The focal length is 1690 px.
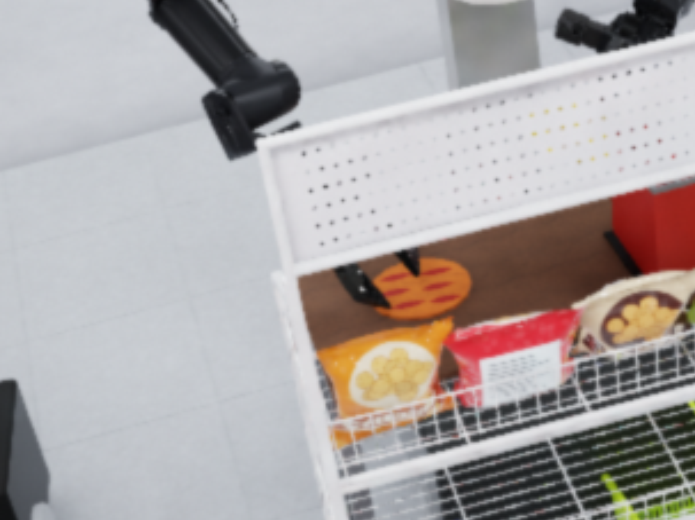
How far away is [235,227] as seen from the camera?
4175 millimetres

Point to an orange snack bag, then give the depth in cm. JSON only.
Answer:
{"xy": [395, 379], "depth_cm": 207.3}

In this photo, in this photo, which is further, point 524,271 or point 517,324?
point 524,271

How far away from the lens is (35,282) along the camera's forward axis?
162.16 inches

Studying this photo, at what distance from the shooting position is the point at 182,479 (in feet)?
11.45

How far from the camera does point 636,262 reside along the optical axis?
2372 mm

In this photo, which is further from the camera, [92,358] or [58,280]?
[58,280]

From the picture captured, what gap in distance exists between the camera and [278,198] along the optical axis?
6.138ft

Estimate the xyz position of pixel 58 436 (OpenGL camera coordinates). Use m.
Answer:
(-0.623, -0.381, -3.657)

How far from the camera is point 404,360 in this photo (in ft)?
6.77

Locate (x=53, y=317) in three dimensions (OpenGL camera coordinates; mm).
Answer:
(-693, -135, -3998)

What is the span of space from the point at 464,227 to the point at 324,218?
166 mm

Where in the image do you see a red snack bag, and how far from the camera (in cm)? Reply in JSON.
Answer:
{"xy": [524, 333], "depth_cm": 207.8}

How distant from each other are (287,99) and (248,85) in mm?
63

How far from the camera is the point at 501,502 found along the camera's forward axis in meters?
3.04

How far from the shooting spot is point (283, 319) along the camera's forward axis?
227.9 centimetres

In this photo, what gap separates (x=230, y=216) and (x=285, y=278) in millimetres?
2292

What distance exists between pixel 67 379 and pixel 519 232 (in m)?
1.62

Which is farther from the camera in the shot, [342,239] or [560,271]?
[560,271]
